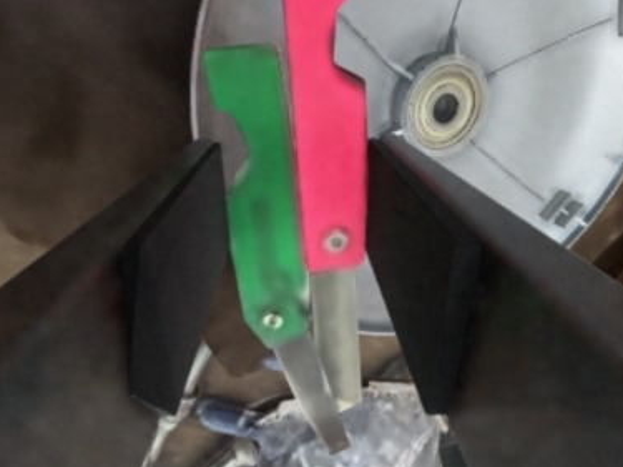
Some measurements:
Operator: What's the distance from my viewpoint to the spot at pixel x=42, y=167? A rough figure will do.
Robot: about 10 cm
Operator: How far is the green folding knife at x=255, y=90 located from the spot at pixel x=42, y=193? A rough figure will do.
Robot: about 8 cm
Operator: Nearer to camera: the green folding knife at x=255, y=90, or the spot at pixel x=504, y=137?
Robot: the green folding knife at x=255, y=90
Operator: What's the depth to the spot at pixel x=583, y=19? A rough figure will do.
Robot: about 15 cm
Operator: the depth at the spot at pixel x=567, y=87? A rough figure will do.
Robot: about 17 cm
Operator: From the camera's point of view, which is nearer: the spot at pixel x=92, y=68 or the spot at pixel x=303, y=426?
Robot: the spot at pixel x=92, y=68
